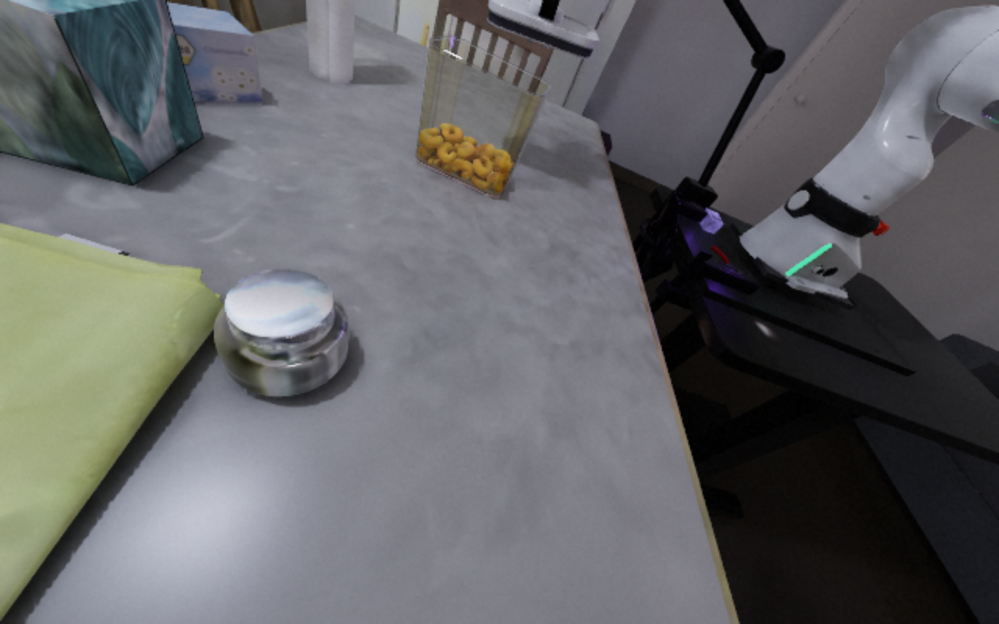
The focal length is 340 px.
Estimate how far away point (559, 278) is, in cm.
44.9
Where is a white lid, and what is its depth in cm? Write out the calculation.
Position in the image: (559, 31)
Opposite edges: (488, 4), (597, 44)
Size in the image = sqrt((597 - 488)^2 + (44 - 4)^2) = 116 px
Physical size ≈ 15.5 cm
Distance = focal length * physical size / size in the image = 340 * 15.5 / 116 = 45.4 cm
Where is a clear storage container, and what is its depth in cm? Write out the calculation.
Position in the image: (484, 102)
Opposite edges: (423, 94), (527, 140)
Size in the image = sqrt((527 - 423)^2 + (140 - 94)^2) = 114 px
Physical size ≈ 15.0 cm
Distance = focal length * physical size / size in the image = 340 * 15.0 / 114 = 44.7 cm
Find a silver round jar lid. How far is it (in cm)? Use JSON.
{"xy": [256, 314], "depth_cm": 21.2}
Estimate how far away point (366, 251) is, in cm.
36.3
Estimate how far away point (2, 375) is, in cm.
18.0
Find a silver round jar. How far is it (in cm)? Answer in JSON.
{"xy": [286, 370], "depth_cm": 21.9}
